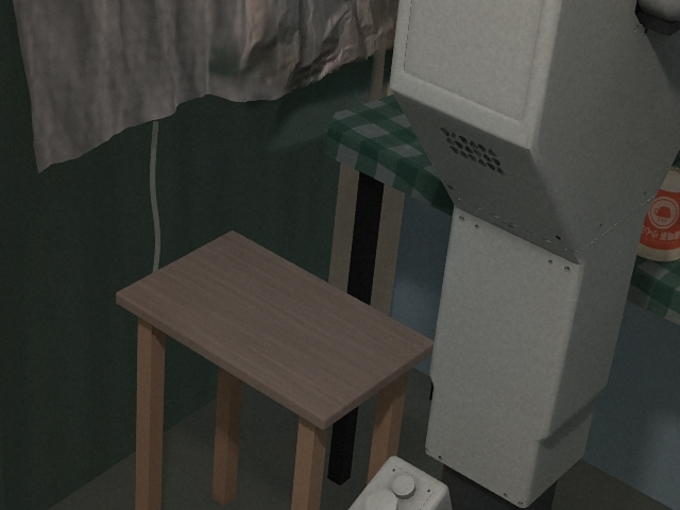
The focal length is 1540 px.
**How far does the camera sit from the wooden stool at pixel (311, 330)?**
2.31 m

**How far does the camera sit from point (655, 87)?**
1.73 m

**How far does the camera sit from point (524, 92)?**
1.53 m

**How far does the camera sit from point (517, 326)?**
1.88 m

